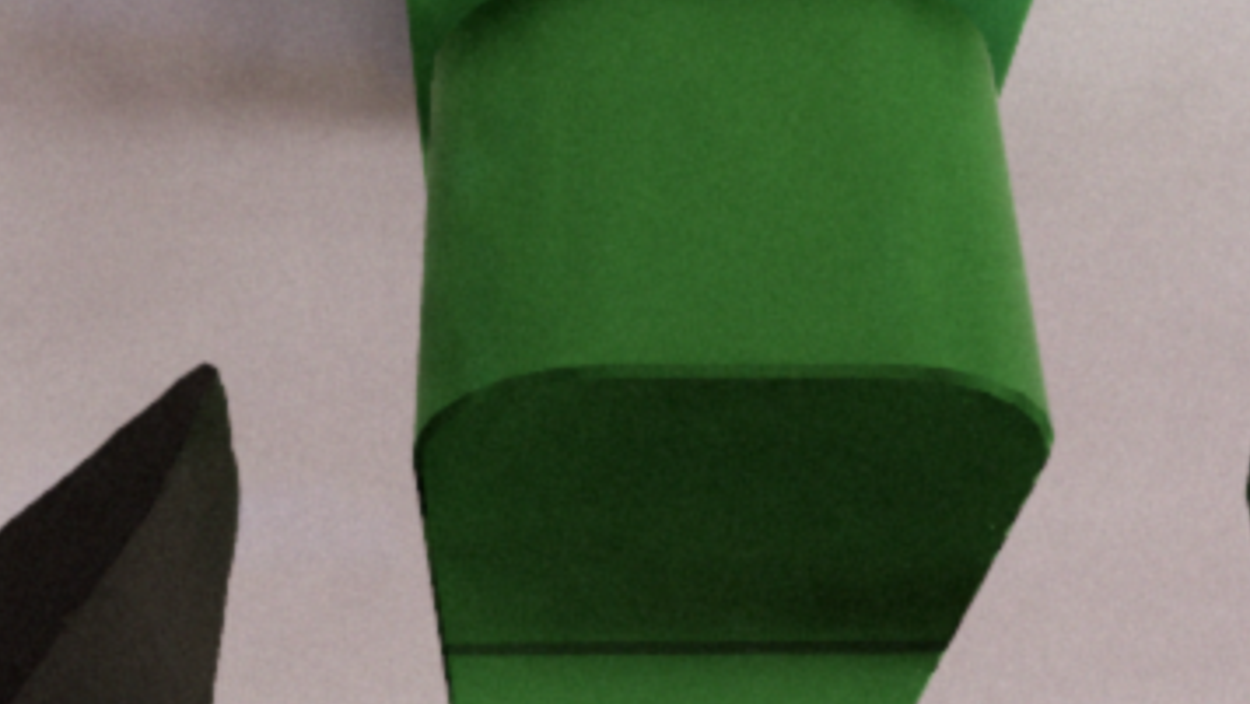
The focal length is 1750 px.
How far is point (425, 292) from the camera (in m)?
0.08
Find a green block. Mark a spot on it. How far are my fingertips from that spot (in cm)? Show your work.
Where the fingertips would meet: at (745, 439), depth: about 10.2 cm
Green block: at (656, 187), depth: about 7.2 cm
Ahead = object depth - fingertip depth = 7.2 - 10.2 = -3.0 cm
Right of the fingertips: about -0.6 cm
Down from the fingertips: about -1.3 cm
Total distance = sqrt(ahead^2 + right^2 + down^2) = sqrt((-3.0)^2 + (-0.6)^2 + (-1.3)^2) = 3.3 cm
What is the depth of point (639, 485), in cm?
7.6
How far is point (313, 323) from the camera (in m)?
0.18
